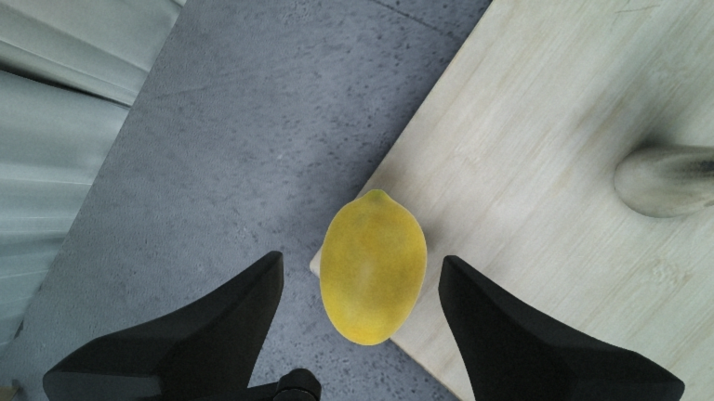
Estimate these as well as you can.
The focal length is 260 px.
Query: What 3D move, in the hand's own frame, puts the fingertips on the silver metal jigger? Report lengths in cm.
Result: Right 14.7cm / up 3.5cm / forward 1.2cm
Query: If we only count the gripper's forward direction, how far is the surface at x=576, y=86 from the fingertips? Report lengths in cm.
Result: About 6.8cm
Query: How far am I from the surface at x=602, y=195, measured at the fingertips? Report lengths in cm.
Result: About 14.7cm
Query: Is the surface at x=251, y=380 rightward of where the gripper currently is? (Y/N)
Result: N
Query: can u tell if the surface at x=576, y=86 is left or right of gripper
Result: Right
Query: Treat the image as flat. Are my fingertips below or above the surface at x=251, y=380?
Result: Above
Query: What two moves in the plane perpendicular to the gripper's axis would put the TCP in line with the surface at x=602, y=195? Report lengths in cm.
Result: Right 13.9cm / up 2.4cm
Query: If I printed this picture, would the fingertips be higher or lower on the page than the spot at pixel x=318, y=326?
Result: Higher
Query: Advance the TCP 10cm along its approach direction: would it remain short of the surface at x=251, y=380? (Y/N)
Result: N
